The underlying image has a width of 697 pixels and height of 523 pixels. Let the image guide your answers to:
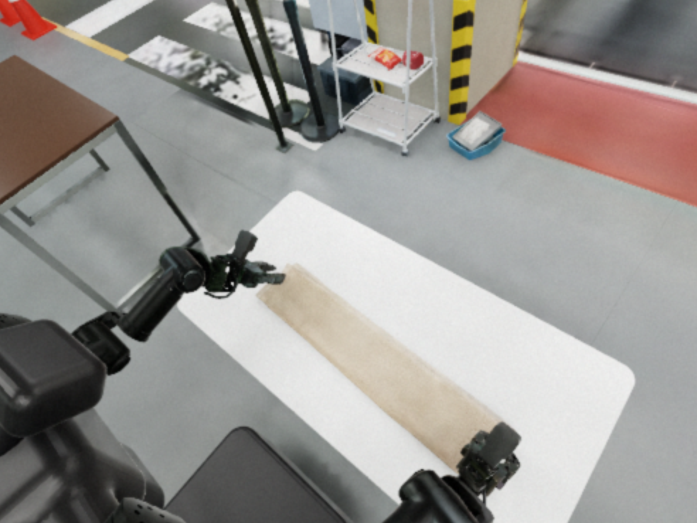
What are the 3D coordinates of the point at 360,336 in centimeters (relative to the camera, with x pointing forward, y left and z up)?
(121.2, -3.4, -21.2)

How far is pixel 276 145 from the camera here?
3028 millimetres

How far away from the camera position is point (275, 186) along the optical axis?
2786mm

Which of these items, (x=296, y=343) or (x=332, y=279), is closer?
(x=296, y=343)

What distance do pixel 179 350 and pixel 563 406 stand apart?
5.964ft

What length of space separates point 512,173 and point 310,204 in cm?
151.6

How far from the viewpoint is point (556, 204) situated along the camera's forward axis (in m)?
2.341

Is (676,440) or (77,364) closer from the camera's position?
(77,364)

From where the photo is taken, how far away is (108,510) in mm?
532

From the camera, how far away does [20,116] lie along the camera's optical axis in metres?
2.046

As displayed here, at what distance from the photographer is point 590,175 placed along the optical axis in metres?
2.421

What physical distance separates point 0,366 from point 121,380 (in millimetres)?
1874

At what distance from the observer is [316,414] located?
1120 millimetres

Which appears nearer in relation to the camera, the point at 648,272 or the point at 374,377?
the point at 374,377

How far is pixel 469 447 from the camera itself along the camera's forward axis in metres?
0.897

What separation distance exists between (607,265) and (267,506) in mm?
1850

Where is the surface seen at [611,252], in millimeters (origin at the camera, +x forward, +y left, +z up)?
(2120, -1309, 44)

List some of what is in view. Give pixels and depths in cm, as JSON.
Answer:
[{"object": "tan towel", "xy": [398, 367], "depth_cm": 114.2}, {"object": "blue bin", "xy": [482, 141], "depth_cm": 259.9}, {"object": "rack", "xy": [373, 118], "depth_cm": 288.6}, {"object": "post", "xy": [319, 121], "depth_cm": 296.1}]
